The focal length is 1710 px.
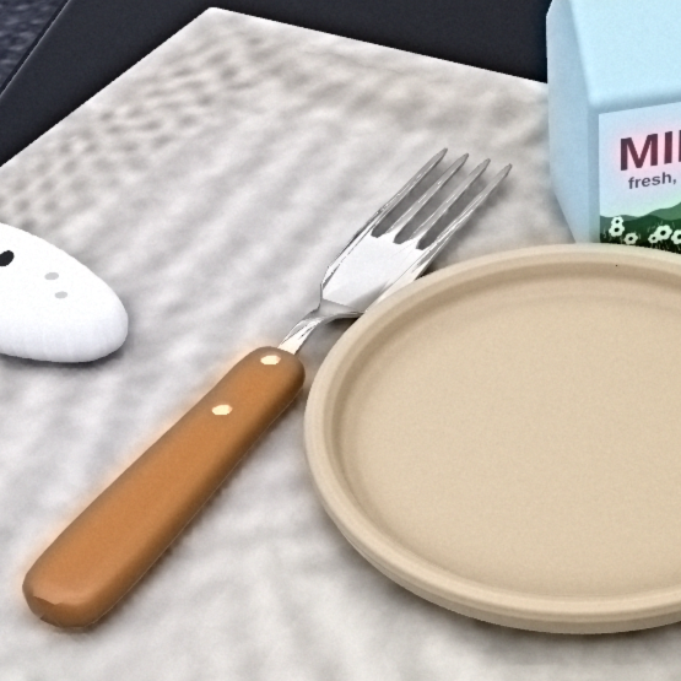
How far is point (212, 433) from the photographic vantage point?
1.300ft

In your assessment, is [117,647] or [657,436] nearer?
[117,647]

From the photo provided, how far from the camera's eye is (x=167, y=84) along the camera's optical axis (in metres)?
0.55

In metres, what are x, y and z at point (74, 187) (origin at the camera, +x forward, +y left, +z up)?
(0.502, 0.077, 0.045)

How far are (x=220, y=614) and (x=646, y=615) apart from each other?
0.09 metres

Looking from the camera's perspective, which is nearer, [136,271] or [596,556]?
[596,556]

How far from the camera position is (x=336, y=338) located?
436 mm

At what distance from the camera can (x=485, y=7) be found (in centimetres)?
57.2

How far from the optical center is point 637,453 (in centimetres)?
38.4

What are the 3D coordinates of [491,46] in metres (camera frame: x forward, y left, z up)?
(0.551, -0.049, 0.096)

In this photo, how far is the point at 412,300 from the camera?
1.387 ft

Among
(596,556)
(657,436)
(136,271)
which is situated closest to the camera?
(596,556)

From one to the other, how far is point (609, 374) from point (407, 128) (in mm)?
135

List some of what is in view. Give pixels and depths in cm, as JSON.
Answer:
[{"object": "light blue box", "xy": [646, 60], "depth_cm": 40.9}, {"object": "fork", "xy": [69, 583], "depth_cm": 36.4}, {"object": "white toy", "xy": [27, 308], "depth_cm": 43.2}, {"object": "beige round plate", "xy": [574, 503], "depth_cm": 37.4}]

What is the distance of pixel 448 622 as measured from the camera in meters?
0.36

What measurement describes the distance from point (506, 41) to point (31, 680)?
0.28 metres

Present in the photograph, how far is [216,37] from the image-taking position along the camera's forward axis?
56.6 centimetres

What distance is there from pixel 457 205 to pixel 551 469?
0.12 metres
